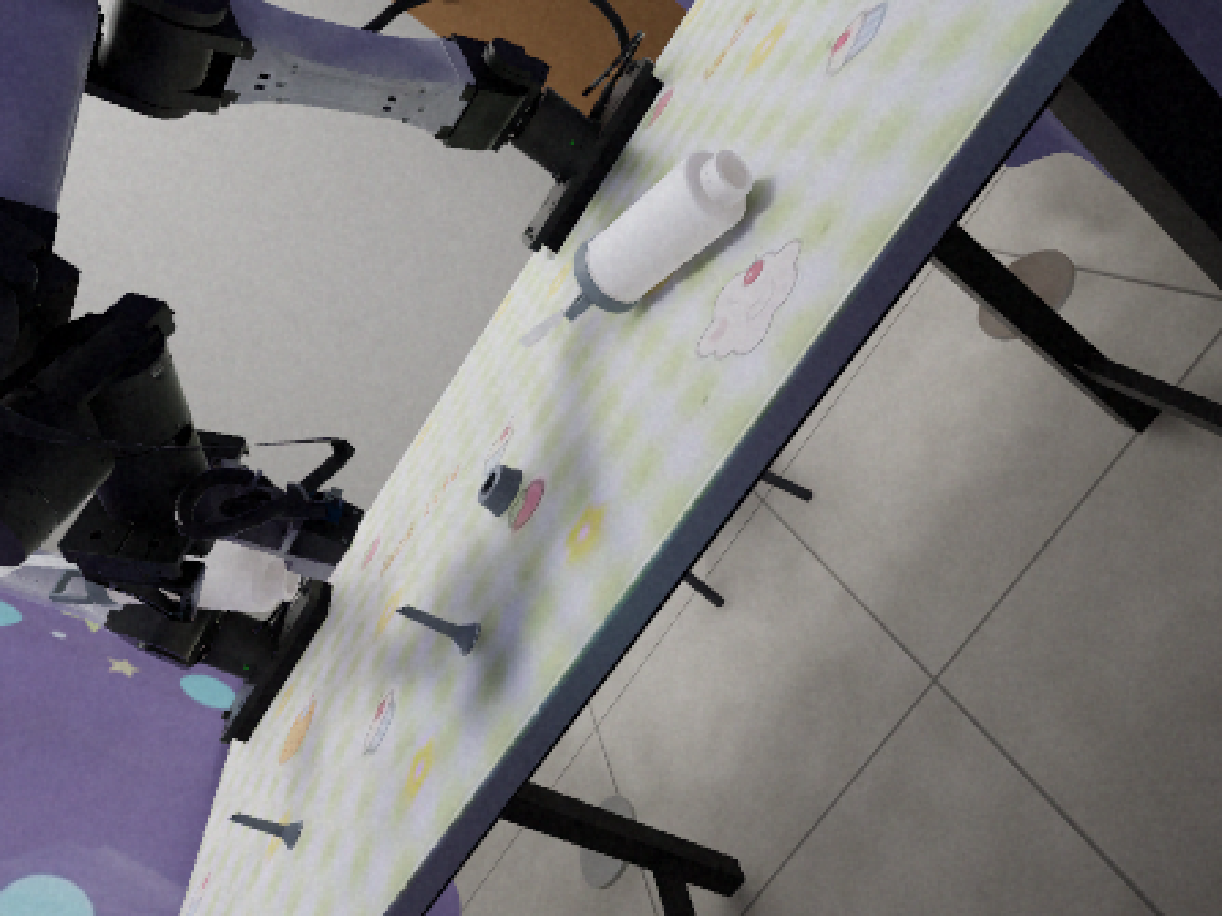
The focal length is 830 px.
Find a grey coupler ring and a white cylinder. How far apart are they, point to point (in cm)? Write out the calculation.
Grey coupler ring: pixel (498, 493), depth ≈ 54.7 cm
White cylinder: pixel (624, 280), depth ≈ 49.6 cm
Offset in the image plane ≈ 15.2 cm
Depth offset = 54.7 - 49.6 = 5.1 cm
Straight-line distance = √(offset in the image plane² + depth offset²) = √(15.2² + 5.1²) = 16.0 cm
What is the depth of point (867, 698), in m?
1.203
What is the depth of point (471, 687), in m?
0.456
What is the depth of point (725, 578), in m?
1.642
